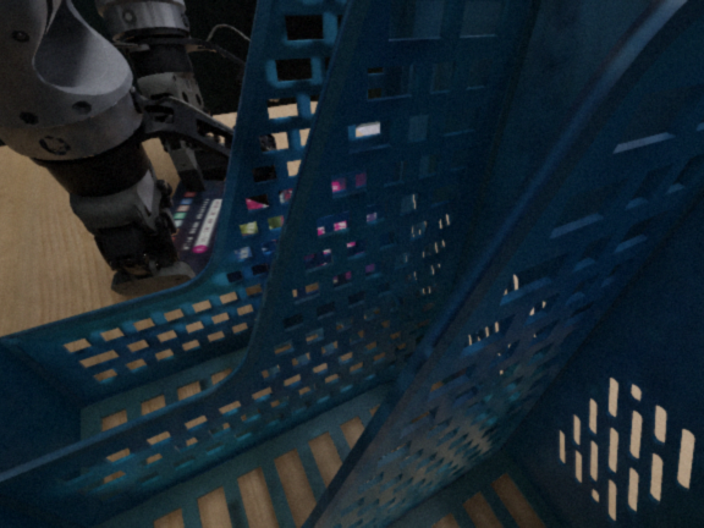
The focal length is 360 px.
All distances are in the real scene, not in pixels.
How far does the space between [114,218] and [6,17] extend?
0.13 m

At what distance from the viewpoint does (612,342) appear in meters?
0.14

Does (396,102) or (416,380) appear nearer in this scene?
(416,380)

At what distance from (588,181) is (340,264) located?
0.12 m

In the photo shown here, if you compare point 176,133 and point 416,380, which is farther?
point 176,133

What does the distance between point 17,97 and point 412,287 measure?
0.715 ft

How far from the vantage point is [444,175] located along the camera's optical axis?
6.55 inches

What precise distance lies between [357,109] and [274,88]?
0.09 metres

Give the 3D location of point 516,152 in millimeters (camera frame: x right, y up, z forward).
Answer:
(77, 52, 161)

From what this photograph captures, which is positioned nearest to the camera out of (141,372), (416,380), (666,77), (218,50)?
(666,77)

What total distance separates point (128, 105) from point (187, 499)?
0.797 ft

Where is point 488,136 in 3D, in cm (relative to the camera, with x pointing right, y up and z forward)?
(6.4, 6.0, 16.3)

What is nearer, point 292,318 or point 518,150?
point 518,150

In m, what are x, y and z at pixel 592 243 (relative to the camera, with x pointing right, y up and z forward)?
(0.099, 0.008, 0.140)

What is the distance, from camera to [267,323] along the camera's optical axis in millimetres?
176

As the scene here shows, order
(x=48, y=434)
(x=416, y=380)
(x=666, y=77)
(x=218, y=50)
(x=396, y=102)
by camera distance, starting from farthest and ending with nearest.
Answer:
(x=218, y=50) → (x=48, y=434) → (x=396, y=102) → (x=416, y=380) → (x=666, y=77)

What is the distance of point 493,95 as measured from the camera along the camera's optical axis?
14.9 centimetres

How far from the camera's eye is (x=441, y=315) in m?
0.08

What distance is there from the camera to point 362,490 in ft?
0.45

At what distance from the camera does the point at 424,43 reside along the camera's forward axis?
121 mm

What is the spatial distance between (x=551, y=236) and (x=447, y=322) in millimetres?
29

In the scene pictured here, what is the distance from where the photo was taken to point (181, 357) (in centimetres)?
28.7

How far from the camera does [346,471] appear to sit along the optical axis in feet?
0.37
